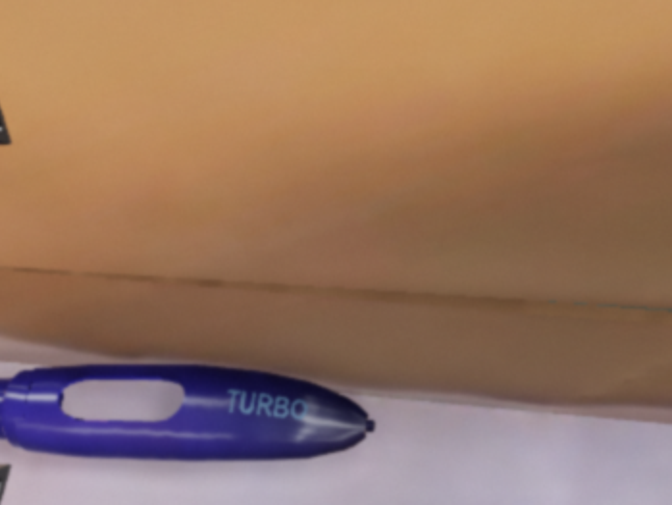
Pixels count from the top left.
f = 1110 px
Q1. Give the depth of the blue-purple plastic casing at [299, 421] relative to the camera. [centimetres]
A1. The depth of the blue-purple plastic casing at [299, 421] is 43.0 centimetres.

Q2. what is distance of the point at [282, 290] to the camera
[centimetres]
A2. The estimated depth of the point at [282, 290] from the camera is 38.8 centimetres.

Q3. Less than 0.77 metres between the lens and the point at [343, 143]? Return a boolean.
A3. True

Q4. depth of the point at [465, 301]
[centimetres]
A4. The camera sees the point at [465, 301] at a depth of 37.0 centimetres.

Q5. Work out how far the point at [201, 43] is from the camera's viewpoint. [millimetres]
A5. The point at [201, 43] has a depth from the camera of 292 millimetres.

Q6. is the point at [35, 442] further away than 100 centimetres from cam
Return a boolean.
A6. False

